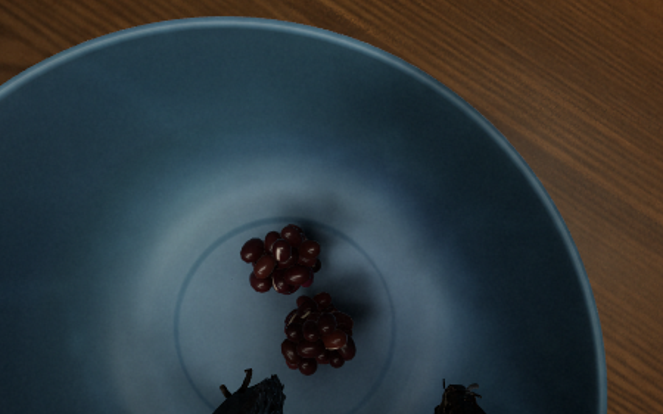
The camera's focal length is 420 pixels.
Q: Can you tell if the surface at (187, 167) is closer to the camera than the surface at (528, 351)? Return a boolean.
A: false
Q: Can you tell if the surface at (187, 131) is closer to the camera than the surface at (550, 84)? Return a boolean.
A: true
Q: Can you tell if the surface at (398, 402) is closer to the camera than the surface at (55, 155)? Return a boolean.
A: false
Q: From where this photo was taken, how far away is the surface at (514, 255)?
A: 11.0 cm
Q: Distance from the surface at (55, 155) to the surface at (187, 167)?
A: 4.0 cm
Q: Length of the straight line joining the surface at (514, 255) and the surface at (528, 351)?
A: 2.8 cm
